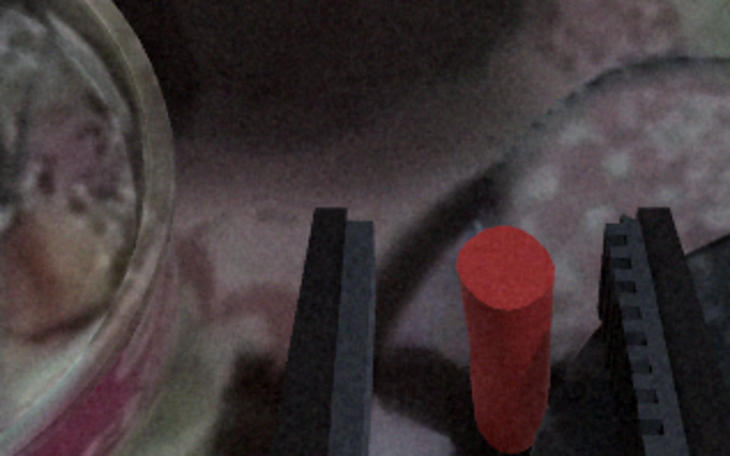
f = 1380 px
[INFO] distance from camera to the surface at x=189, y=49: 0.22 metres
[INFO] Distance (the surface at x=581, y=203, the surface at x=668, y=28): 0.03 metres
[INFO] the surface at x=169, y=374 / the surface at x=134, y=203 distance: 0.03 metres
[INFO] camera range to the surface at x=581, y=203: 0.20 metres
